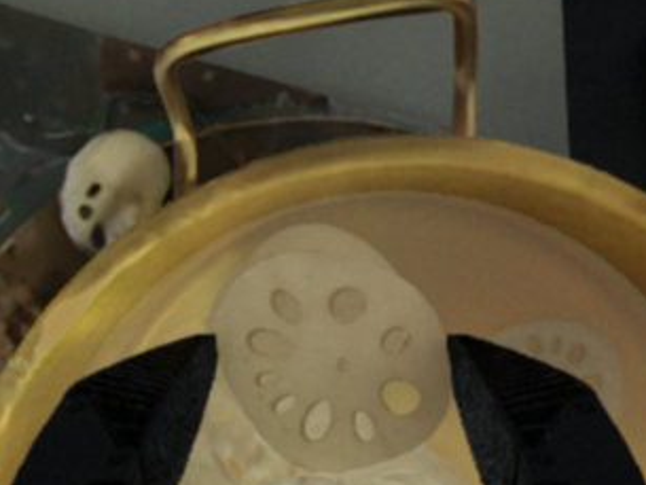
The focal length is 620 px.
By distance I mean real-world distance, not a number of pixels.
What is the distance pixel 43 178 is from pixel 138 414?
0.261 meters

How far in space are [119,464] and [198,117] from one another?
0.248m

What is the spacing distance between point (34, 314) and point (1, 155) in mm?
118

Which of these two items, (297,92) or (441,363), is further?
(297,92)

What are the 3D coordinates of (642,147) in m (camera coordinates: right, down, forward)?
(0.425, -0.126, 0.826)

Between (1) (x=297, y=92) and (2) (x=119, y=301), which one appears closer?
(2) (x=119, y=301)

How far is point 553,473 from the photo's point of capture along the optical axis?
124 millimetres

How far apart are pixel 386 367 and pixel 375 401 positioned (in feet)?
0.037

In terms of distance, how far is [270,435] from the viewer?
0.195 metres

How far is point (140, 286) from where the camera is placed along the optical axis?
24.3 cm

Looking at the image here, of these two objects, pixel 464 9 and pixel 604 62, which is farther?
pixel 604 62

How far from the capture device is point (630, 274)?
24.6cm

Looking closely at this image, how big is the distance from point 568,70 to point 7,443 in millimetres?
813

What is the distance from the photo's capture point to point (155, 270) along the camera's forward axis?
238 mm

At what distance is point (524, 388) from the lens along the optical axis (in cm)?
15.3

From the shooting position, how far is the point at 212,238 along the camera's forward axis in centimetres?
25.1

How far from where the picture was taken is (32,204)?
36.5 centimetres

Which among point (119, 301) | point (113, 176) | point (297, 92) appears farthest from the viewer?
point (297, 92)

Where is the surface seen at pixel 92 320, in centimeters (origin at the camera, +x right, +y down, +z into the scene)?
(-8.3, 2.8, 22.5)

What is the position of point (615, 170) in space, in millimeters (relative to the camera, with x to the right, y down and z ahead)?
(389, -95, 825)

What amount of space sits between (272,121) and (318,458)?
0.169 metres

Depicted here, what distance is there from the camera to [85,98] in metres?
0.368

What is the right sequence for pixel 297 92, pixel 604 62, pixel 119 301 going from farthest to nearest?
pixel 604 62 → pixel 297 92 → pixel 119 301
